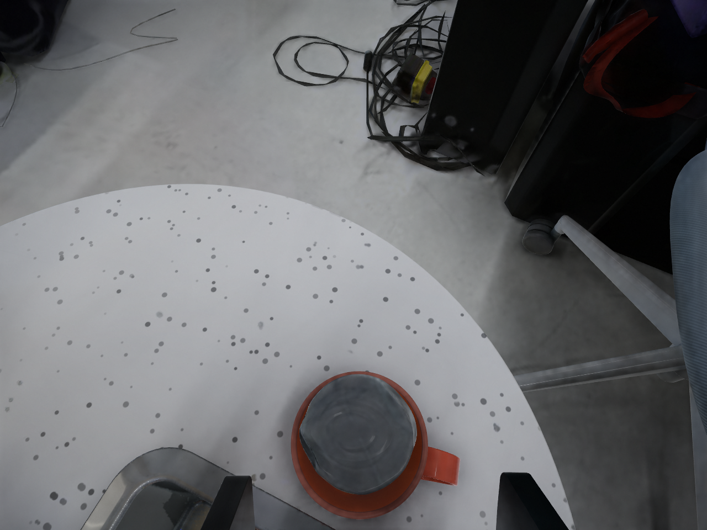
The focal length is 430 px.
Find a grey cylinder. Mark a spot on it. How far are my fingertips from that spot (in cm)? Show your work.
Where the fingertips would meet: pixel (373, 490), depth ≈ 12.7 cm
Grey cylinder: pixel (351, 430), depth ≈ 15.9 cm
Ahead = object depth - fingertip depth = 15.9 - 12.7 = 3.2 cm
Right of the fingertips ≈ -0.7 cm
Down from the fingertips ≈ -0.5 cm
Total distance = √(ahead² + right² + down²) = √(3.2² + (-0.7)² + (-0.5)²) = 3.3 cm
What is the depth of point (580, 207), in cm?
84.5
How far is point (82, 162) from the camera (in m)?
1.022
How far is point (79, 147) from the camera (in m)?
1.044
